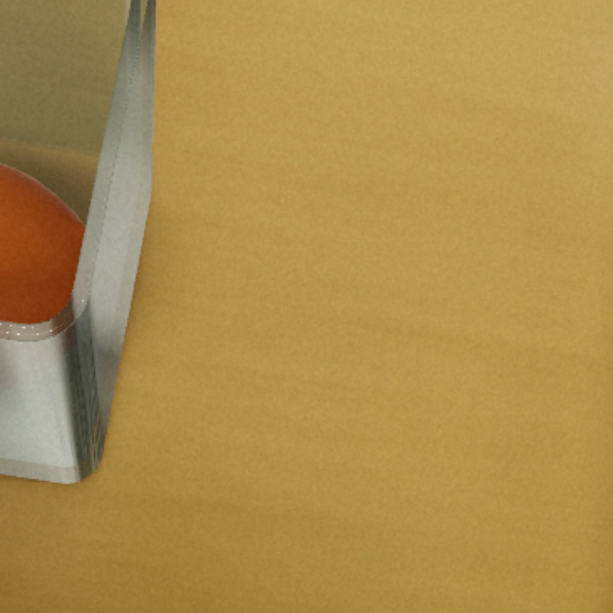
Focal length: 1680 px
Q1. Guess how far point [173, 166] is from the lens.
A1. 284 millimetres.

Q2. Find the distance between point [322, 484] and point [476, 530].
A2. 25 millimetres.

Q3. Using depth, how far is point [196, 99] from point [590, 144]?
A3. 69 millimetres.

